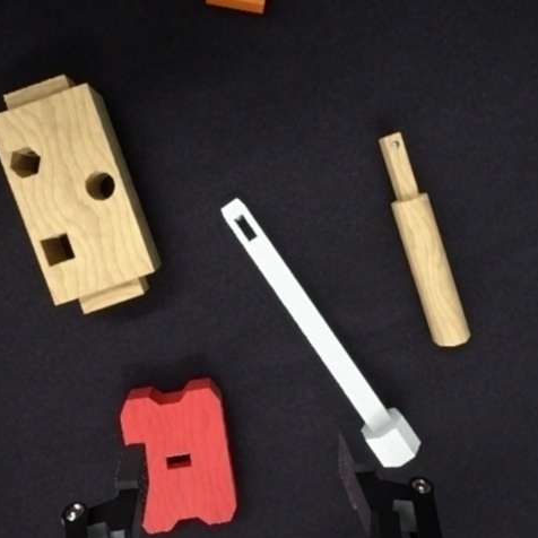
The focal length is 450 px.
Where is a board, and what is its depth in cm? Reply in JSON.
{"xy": [68, 150], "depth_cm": 24.3}
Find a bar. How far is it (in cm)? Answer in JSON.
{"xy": [398, 447], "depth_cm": 25.9}
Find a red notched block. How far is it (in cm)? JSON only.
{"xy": [178, 423], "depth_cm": 26.8}
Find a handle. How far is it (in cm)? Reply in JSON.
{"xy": [441, 326], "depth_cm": 26.5}
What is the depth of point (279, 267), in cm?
26.9
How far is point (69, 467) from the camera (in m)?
0.286
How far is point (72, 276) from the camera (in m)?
0.247
